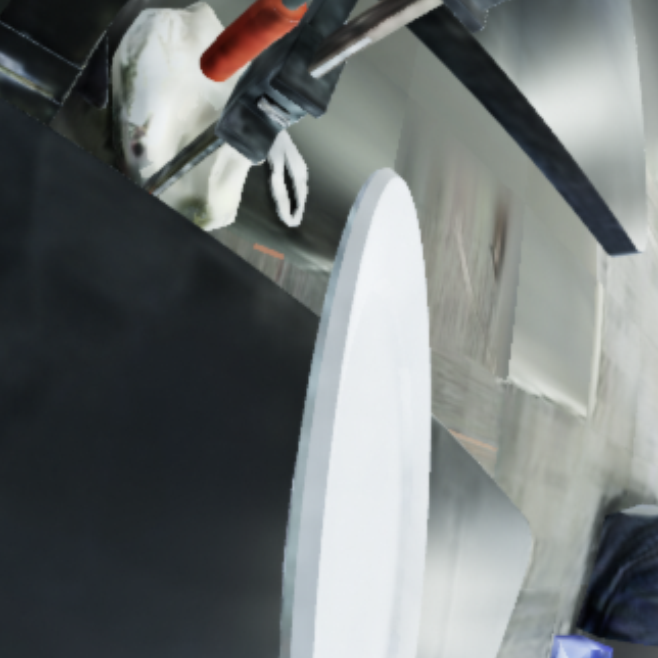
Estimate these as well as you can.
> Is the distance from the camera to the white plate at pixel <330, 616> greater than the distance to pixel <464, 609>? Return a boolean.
false
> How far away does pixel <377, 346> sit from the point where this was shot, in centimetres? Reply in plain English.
The depth is 15.9 cm.
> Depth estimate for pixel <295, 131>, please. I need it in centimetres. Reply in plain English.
Roughly 116.4 cm.
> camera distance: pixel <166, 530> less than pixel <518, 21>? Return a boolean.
true
